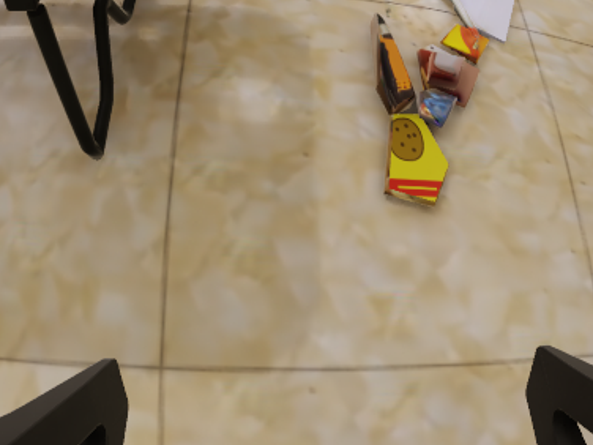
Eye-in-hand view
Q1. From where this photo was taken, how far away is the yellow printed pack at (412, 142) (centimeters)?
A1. About 60.8 cm.

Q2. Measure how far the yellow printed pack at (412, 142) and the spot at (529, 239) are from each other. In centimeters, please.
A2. Somewhere around 17.6 cm.

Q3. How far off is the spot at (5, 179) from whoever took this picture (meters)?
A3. Roughly 0.522 m.

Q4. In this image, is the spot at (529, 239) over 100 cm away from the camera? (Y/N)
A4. N.

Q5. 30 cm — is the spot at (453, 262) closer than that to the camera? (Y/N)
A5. N.

